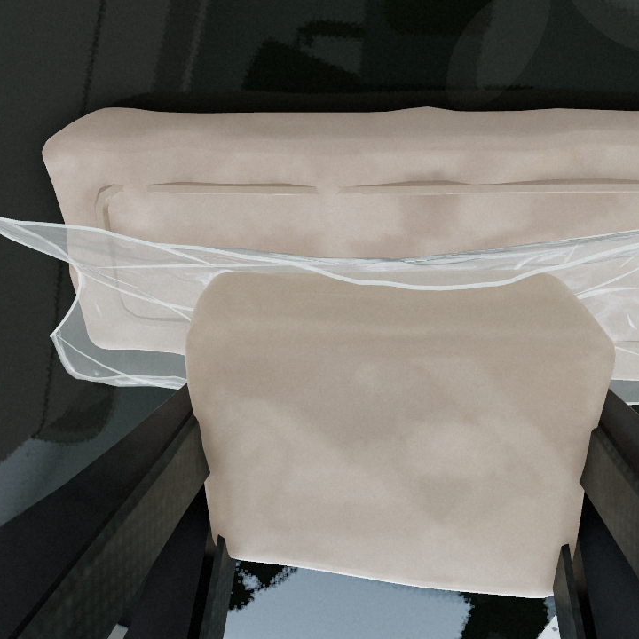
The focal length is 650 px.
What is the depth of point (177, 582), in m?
0.087
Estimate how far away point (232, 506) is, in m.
0.087
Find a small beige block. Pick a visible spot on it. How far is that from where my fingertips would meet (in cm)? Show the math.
Where the fingertips would meet: at (389, 400), depth ≈ 10.1 cm
Small beige block: at (473, 502), depth ≈ 8.5 cm
Forward = object depth - fingertip depth = 8.5 - 10.1 = -1.6 cm
Right of the fingertips ≈ 1.1 cm
Down from the fingertips ≈ 1.1 cm
Straight-line distance = √(forward² + right² + down²) = √((-1.6)² + 1.1² + 1.1²) = 2.2 cm
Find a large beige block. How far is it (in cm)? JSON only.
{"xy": [461, 193], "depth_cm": 11.6}
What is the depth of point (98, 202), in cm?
12.0
